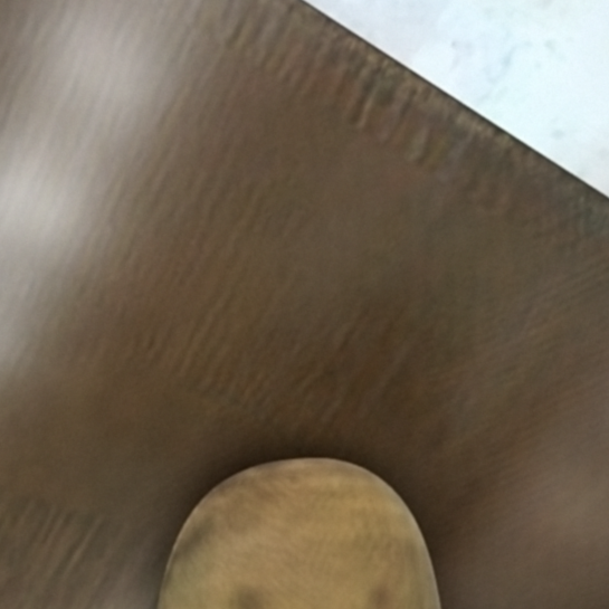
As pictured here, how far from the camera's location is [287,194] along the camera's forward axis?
7.9 cm

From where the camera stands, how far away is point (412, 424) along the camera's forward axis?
0.286 feet

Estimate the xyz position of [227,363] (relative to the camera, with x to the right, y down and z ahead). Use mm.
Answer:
(-12, 9, 82)

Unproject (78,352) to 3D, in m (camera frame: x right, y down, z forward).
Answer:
(-0.035, 0.008, 0.080)

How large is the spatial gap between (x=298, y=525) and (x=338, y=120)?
0.054 m

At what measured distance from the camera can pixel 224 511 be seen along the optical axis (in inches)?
2.58

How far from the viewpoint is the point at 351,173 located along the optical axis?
7.9 centimetres

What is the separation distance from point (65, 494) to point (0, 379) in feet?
0.072

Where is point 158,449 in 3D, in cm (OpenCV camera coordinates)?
(-2.4, 2.4, 8.4)

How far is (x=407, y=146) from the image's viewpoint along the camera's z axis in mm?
80

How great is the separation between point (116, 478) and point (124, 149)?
0.169 feet

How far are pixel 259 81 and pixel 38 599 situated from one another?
0.303ft

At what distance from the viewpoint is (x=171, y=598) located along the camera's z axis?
0.064 m

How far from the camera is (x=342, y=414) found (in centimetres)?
8.6

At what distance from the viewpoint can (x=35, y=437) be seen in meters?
0.081

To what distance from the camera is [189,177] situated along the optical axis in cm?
7.7
